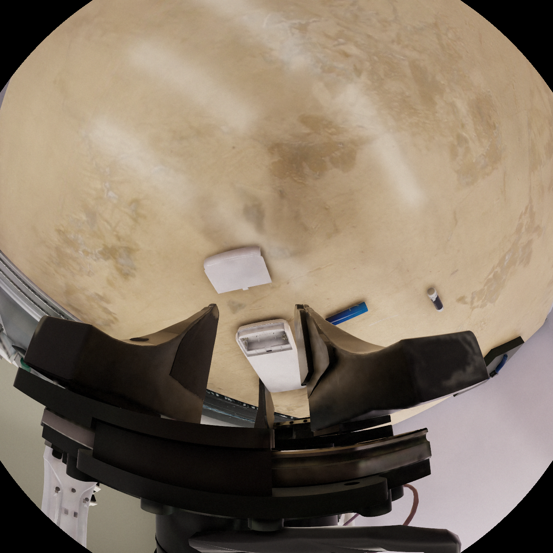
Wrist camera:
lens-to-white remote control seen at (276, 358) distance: 233 millimeters
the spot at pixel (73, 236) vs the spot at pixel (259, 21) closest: The spot at pixel (259, 21)
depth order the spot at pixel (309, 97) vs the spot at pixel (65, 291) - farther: The spot at pixel (65, 291)
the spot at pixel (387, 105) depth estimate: 107 millimeters
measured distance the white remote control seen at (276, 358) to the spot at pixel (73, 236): 240 millimeters
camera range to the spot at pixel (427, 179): 138 millimeters
